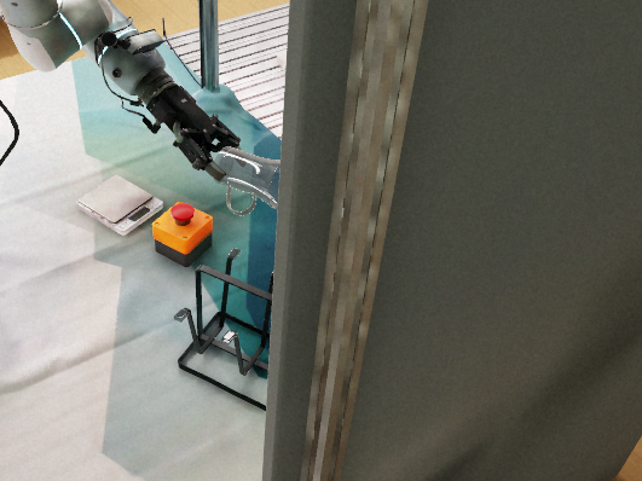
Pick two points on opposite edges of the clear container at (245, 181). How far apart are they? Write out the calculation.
Real size ~ 11.3 cm
Edges: (244, 216), (247, 153)
Size in pixels = sqrt((247 - 244)**2 + (216 - 153)**2) = 63 px
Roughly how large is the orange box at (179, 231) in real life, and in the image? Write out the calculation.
Real size ~ 10.5 cm
Edges: (156, 219), (208, 247)
Size in pixels = sqrt((208 - 156)**2 + (247 - 219)**2) = 59 px
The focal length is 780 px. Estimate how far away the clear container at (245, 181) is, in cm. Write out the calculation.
Depth = focal length * real size / size in pixels = 780 * 11.3 / 63 = 139.9 cm
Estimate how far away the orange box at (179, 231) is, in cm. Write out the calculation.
Depth = focal length * real size / size in pixels = 780 * 10.5 / 59 = 138.8 cm
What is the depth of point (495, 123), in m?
0.645
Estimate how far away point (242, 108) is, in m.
1.712
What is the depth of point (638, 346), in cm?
132.3
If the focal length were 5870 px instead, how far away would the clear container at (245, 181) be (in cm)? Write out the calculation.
Depth = focal length * real size / size in pixels = 5870 * 11.3 / 63 = 1052.9 cm
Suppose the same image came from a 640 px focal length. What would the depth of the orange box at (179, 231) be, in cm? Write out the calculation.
Depth = focal length * real size / size in pixels = 640 * 10.5 / 59 = 113.9 cm
